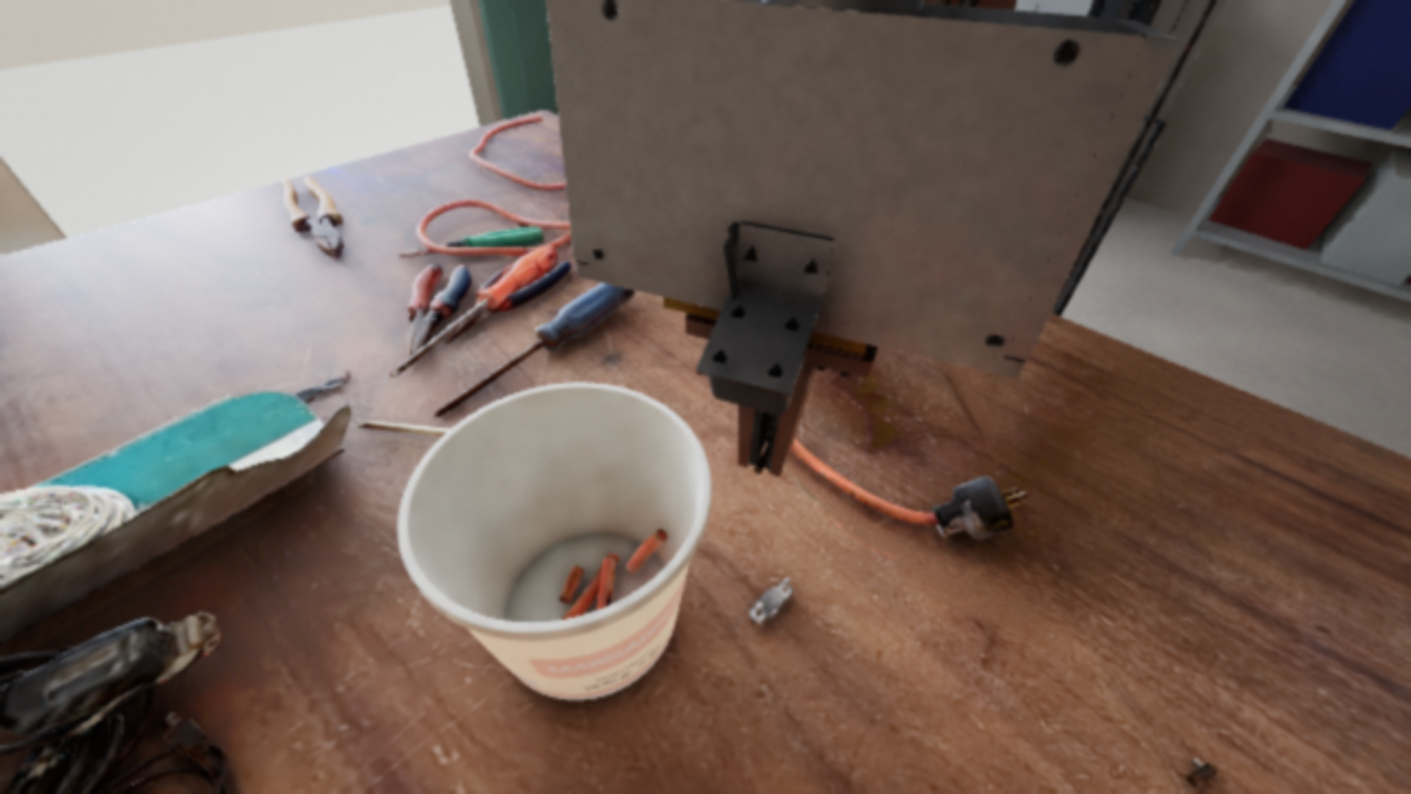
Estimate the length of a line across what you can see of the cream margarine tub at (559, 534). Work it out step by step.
True span ≈ 13.4 cm
Opposite edges: (474, 637), (666, 408)
Span in the image = √((666 − 474)² + (637 − 408)²) = 299 px
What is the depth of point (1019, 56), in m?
0.122
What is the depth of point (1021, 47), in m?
0.121
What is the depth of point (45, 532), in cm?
35.9
